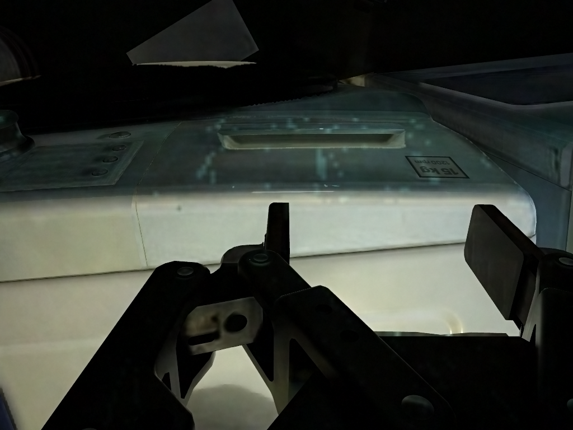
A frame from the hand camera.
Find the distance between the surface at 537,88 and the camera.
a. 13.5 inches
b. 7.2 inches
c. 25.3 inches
c. 25.3 inches
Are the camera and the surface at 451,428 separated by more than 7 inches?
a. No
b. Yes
a. No
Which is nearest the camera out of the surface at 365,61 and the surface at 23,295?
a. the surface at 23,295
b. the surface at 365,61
a. the surface at 23,295
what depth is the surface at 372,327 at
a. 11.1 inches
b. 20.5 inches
a. 11.1 inches
